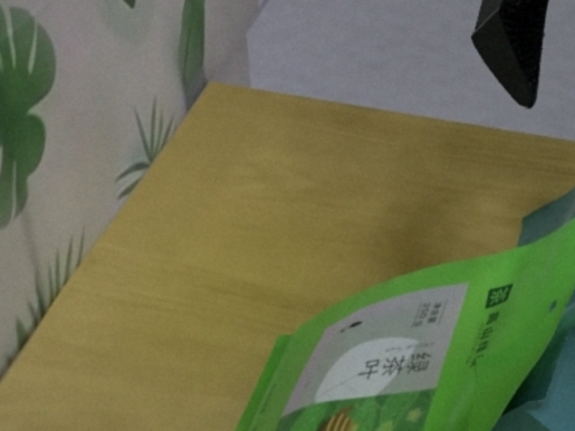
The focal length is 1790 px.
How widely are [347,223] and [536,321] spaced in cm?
33.4

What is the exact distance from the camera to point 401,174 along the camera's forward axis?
117.9cm

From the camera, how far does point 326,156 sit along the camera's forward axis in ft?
3.937

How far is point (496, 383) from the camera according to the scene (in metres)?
0.776

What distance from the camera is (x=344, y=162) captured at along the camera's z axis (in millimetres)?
1193

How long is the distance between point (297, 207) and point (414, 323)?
0.280 m

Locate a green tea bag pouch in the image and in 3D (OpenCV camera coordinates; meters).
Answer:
[316,417], at (0.014, 0.100, 0.886)

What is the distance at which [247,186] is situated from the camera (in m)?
1.183

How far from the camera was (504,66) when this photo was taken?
88.1cm

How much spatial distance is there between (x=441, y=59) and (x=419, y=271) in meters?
1.640

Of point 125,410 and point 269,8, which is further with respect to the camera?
point 269,8

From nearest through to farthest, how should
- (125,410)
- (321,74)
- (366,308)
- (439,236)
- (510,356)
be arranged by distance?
1. (510,356)
2. (366,308)
3. (125,410)
4. (439,236)
5. (321,74)

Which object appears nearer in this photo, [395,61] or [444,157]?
[444,157]

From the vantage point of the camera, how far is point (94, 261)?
1.138m

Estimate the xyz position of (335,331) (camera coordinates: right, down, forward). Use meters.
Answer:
(0.025, 0.061, 0.941)

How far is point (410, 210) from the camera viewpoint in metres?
1.150

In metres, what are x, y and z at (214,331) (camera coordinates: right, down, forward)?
(-0.044, 0.070, 1.080)

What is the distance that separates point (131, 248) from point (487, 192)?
0.760 ft
